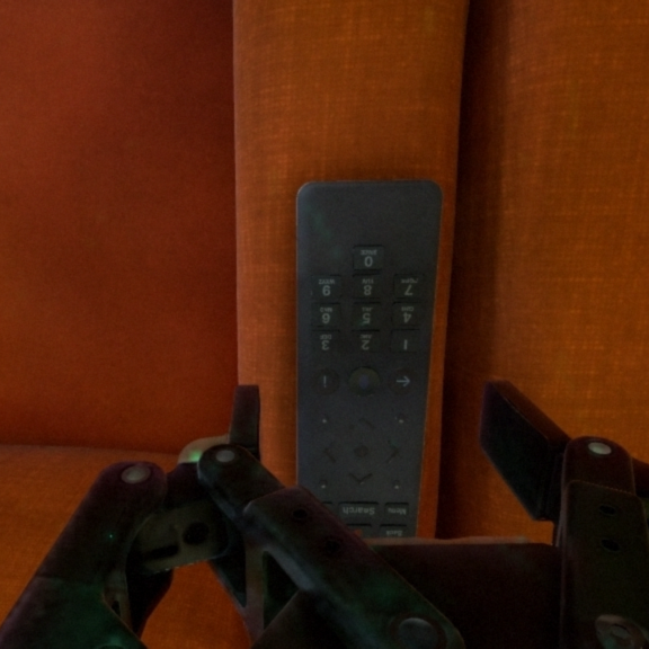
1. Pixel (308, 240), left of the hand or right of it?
For pixel (308, 240), it's left.
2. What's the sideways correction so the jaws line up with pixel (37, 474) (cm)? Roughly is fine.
18 cm left, approximately.
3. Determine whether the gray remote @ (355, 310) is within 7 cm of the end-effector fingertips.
yes
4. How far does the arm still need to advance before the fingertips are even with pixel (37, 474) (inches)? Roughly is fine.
It's 7 in.
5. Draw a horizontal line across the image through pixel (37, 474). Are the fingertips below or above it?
In the image, the fingertips are above pixel (37, 474).
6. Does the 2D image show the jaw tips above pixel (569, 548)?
Yes.
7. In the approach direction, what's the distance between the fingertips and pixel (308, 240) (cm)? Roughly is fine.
About 2 cm along the axis.
